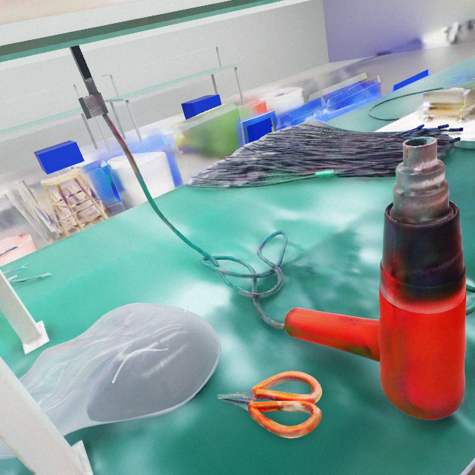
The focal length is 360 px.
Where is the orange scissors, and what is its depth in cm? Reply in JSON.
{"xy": [298, 405], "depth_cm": 35.6}
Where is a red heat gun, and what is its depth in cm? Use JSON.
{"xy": [425, 246], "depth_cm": 24.8}
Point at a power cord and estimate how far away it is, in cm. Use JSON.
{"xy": [96, 109], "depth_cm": 45.4}
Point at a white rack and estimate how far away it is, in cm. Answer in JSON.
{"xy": [19, 323], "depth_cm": 55.2}
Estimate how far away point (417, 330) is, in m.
0.279
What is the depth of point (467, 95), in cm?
98.1
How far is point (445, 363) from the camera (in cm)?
28.8
